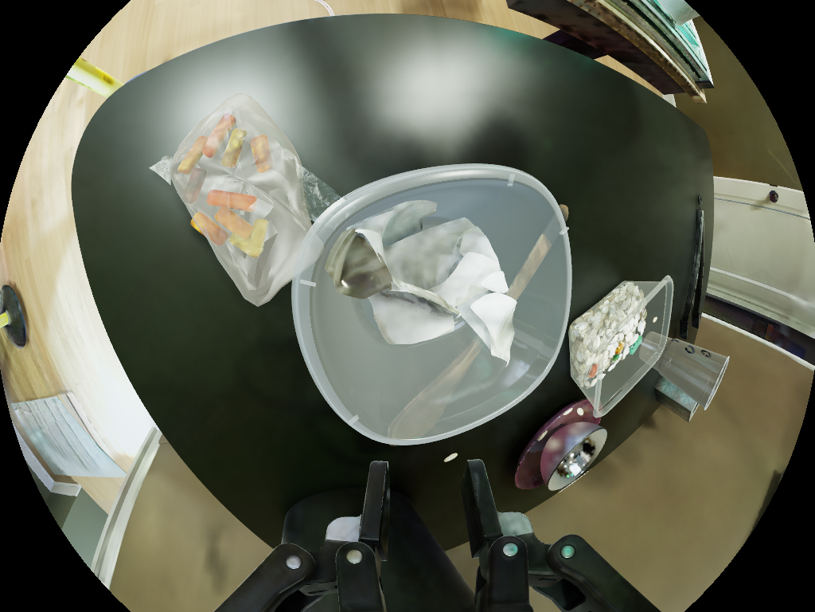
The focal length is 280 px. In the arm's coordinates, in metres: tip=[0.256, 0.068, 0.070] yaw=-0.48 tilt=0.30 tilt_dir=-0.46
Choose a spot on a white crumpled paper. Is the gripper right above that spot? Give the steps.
White crumpled paper: at (454, 274)
Going straight down, the gripper lands at: (373, 357)
Error right in the image: about 0.055 m
Error up in the image: about 0.061 m
Image right, in the arm's axes = (cos(yaw), sin(yaw)) = (cos(-0.48), sin(-0.48)) = (0.887, -0.462)
Image up, in the arm's axes = (-sin(yaw), cos(yaw)) = (0.462, 0.887)
Move = error right * image right + error up * image up = 0.055 * (0.887, -0.462) + 0.061 * (0.462, 0.887) = (0.077, 0.029) m
Goal = tip + move = (0.256, 0.068) + (0.077, 0.029) = (0.333, 0.097) m
Distance to move = sqrt(0.077^2 + 0.029^2) = 0.082 m
Lined up (within 0.02 m)? 0.082 >= 0.02, so no
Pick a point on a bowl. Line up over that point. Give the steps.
Bowl: at (571, 457)
Going straight down, the gripper lands at: (373, 357)
Error right in the image: about 0.312 m
Error up in the image: about -0.258 m
Image right, in the arm's axes = (cos(yaw), sin(yaw)) = (cos(-0.48), sin(-0.48)) = (0.887, -0.462)
Image up, in the arm's axes = (-sin(yaw), cos(yaw)) = (0.462, 0.887)
Move = error right * image right + error up * image up = 0.312 * (0.887, -0.462) + (-0.258) * (0.462, 0.887) = (0.158, -0.373) m
Goal = tip + move = (0.256, 0.068) + (0.158, -0.373) = (0.414, -0.305) m
Distance to move = sqrt(0.158^2 + (-0.373)^2) = 0.405 m
Already lined up (within 0.02 m)? 0.405 >= 0.02, so no
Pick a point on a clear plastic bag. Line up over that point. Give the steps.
Clear plastic bag: at (264, 212)
Going straight down, the gripper lands at: (373, 357)
Error right in the image: about -0.066 m
Error up in the image: about 0.107 m
Image right, in the arm's axes = (cos(yaw), sin(yaw)) = (cos(-0.48), sin(-0.48)) = (0.887, -0.462)
Image up, in the arm's axes = (-sin(yaw), cos(yaw)) = (0.462, 0.887)
Move = error right * image right + error up * image up = -0.066 * (0.887, -0.462) + 0.107 * (0.462, 0.887) = (-0.009, 0.125) m
Goal = tip + move = (0.256, 0.068) + (-0.009, 0.125) = (0.247, 0.193) m
Distance to move = sqrt((-0.009)^2 + 0.125^2) = 0.125 m
Already lined up (within 0.02 m)? 0.125 >= 0.02, so no
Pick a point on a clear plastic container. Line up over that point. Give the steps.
Clear plastic container: at (590, 361)
Going straight down, the gripper lands at: (373, 357)
Error right in the image: about 0.231 m
Error up in the image: about -0.042 m
Image right, in the arm's axes = (cos(yaw), sin(yaw)) = (cos(-0.48), sin(-0.48)) = (0.887, -0.462)
Image up, in the arm's axes = (-sin(yaw), cos(yaw)) = (0.462, 0.887)
Move = error right * image right + error up * image up = 0.231 * (0.887, -0.462) + (-0.042) * (0.462, 0.887) = (0.185, -0.144) m
Goal = tip + move = (0.256, 0.068) + (0.185, -0.144) = (0.441, -0.076) m
Distance to move = sqrt(0.185^2 + (-0.144)^2) = 0.234 m
Already lined up (within 0.02 m)? 0.234 >= 0.02, so no
